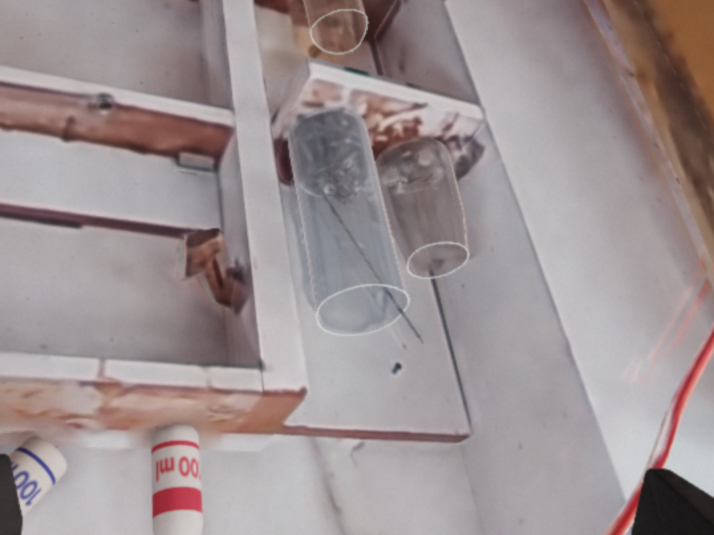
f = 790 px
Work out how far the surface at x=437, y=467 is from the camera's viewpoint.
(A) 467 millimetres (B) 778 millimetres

B

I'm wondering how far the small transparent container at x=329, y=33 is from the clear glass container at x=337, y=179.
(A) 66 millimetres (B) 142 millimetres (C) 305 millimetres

C

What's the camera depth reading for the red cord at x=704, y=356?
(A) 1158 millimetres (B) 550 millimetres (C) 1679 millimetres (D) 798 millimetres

B

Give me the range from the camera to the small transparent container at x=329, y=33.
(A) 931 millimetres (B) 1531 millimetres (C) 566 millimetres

A

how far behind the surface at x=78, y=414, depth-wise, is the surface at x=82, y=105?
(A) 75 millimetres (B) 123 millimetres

B

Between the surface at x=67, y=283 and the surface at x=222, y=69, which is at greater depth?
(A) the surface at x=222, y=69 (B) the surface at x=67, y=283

A

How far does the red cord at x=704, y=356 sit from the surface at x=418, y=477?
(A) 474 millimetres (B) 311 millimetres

B

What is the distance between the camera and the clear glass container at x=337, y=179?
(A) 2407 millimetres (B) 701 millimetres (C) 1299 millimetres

B

